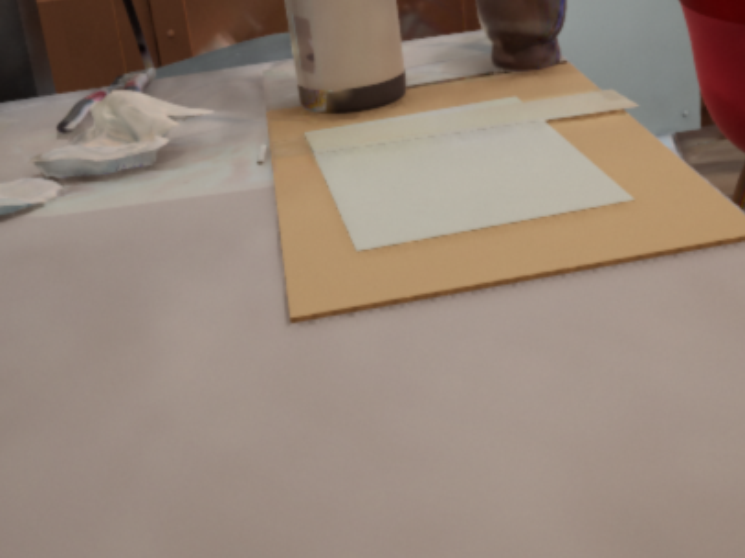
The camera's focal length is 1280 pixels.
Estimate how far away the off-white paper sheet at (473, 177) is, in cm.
80.0
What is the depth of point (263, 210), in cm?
79.6
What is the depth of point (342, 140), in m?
0.894
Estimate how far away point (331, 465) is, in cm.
50.0
